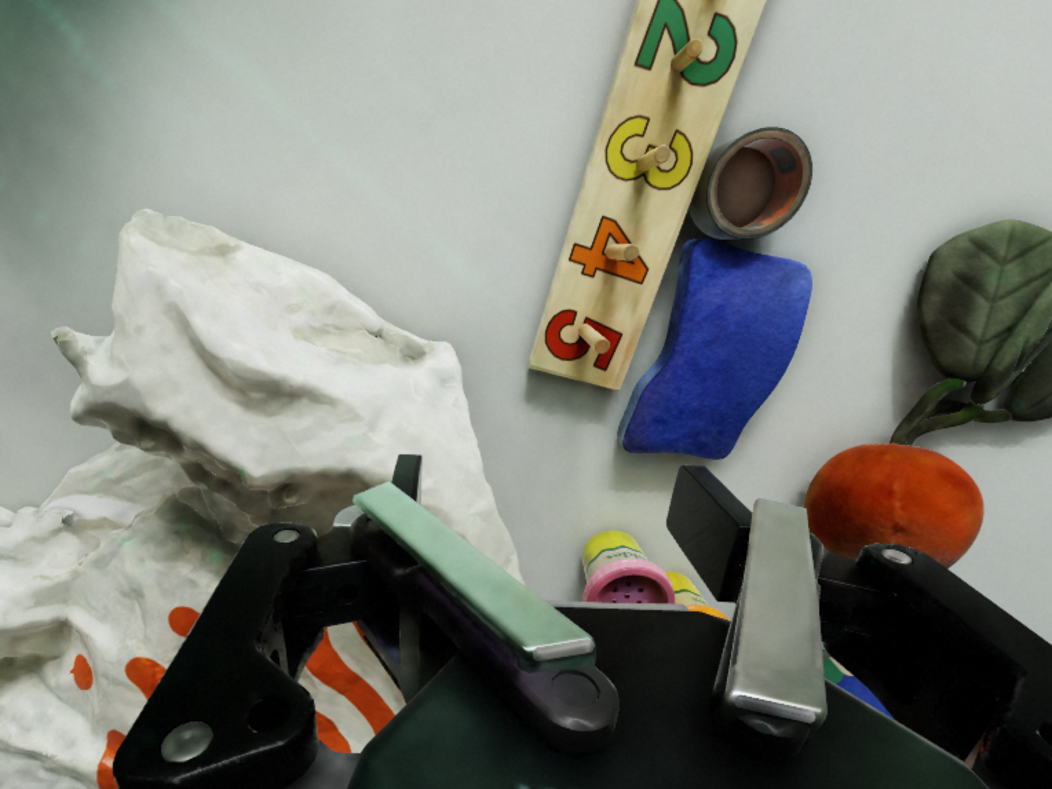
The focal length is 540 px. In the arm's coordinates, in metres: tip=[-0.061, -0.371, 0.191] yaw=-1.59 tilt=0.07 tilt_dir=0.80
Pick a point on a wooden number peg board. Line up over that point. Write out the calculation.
Wooden number peg board: pixel (660, 117)
Going straight down, the gripper lands at: (514, 367)
Offset right in the image ≈ 0.057 m
Offset up in the image ≈ 0.123 m
Image right, in the arm's axes = (cos(yaw), sin(yaw)) = (cos(-1.59), sin(-1.59)) = (-0.019, -1.000)
Image up, in the arm's axes = (-sin(yaw), cos(yaw)) = (1.000, -0.019)
Move = offset right * image right + offset up * image up = 0.057 * (-0.019, -1.000) + 0.123 * (1.000, -0.019) = (0.122, -0.059) m
New position = tip + move = (-0.061, -0.371) + (0.122, -0.059) = (0.061, -0.430) m
Length of the move = sqrt(0.122^2 + (-0.059)^2) = 0.136 m
Already lined up (within 0.02 m)? 0.136 >= 0.02, so no
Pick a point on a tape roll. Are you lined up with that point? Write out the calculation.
Tape roll: pixel (796, 156)
Going straight down, the gripper lands at: (514, 367)
Offset right in the image ≈ 0.118 m
Offset up in the image ≈ 0.107 m
Image right, in the arm's axes = (cos(yaw), sin(yaw)) = (cos(-1.59), sin(-1.59)) = (-0.019, -1.000)
Image up, in the arm's axes = (-sin(yaw), cos(yaw)) = (1.000, -0.019)
Move = offset right * image right + offset up * image up = 0.118 * (-0.019, -1.000) + 0.107 * (1.000, -0.019) = (0.105, -0.120) m
New position = tip + move = (-0.061, -0.371) + (0.105, -0.120) = (0.044, -0.491) m
Length of the move = sqrt(0.105^2 + (-0.120)^2) = 0.159 m
Lined up (within 0.02 m)? 0.159 >= 0.02, so no
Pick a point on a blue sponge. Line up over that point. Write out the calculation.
Blue sponge: pixel (689, 386)
Going straight down, the gripper lands at: (514, 367)
Offset right in the image ≈ 0.094 m
Offset up in the image ≈ -0.002 m
Image right, in the arm's axes = (cos(yaw), sin(yaw)) = (cos(-1.59), sin(-1.59)) = (-0.019, -1.000)
Image up, in the arm's axes = (-sin(yaw), cos(yaw)) = (1.000, -0.019)
Move = offset right * image right + offset up * image up = 0.094 * (-0.019, -1.000) + (-0.002) * (1.000, -0.019) = (-0.004, -0.094) m
New position = tip + move = (-0.061, -0.371) + (-0.004, -0.094) = (-0.065, -0.465) m
Length of the move = sqrt((-0.004)^2 + (-0.094)^2) = 0.094 m
Already lined up (within 0.02 m)? 0.094 >= 0.02, so no
